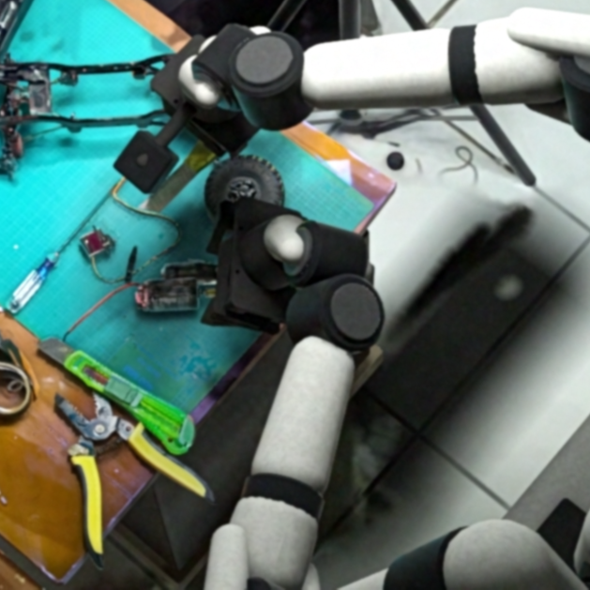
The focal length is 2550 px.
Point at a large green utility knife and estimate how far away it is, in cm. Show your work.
Location: (152, 405)
Edges: (65, 343), (192, 443)
Apparent size = sqrt((192 - 65)^2 + (443 - 343)^2) = 162 px
Real size ≈ 15.1 cm
Distance = focal length * real size / apparent size = 2550 * 15.1 / 162 = 237.7 cm
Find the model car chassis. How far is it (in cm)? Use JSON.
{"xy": [34, 73], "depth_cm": 239.7}
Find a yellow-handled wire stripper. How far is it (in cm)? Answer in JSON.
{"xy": [90, 482], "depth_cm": 229.3}
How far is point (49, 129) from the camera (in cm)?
242.3
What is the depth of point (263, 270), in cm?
217.6
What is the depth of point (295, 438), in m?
2.005
